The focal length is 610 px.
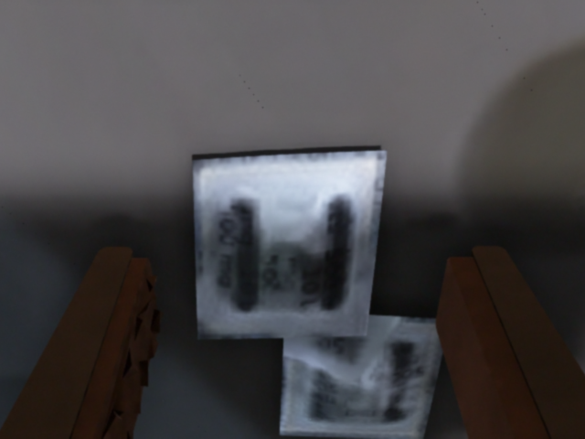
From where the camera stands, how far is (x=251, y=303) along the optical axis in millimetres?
89

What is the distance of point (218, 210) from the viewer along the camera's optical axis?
8.4 centimetres

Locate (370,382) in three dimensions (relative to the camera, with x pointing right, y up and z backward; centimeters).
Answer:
(1.3, -2.7, -10.1)

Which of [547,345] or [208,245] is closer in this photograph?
[547,345]

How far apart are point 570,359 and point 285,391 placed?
0.055m

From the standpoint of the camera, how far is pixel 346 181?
0.082m

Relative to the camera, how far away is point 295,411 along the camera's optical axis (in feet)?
0.357

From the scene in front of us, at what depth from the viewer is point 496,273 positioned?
7.3cm

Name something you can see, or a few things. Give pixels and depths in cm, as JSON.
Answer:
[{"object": "small white packet", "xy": [285, 249], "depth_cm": 8.4}]

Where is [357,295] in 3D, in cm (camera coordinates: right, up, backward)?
(1.0, -1.1, -9.0)

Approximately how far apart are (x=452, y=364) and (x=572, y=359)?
0.053 feet

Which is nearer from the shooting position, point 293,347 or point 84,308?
point 84,308

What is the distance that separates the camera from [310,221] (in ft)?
0.270

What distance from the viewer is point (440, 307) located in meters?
0.081

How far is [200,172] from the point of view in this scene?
0.081m

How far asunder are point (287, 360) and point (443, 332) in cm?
3.2
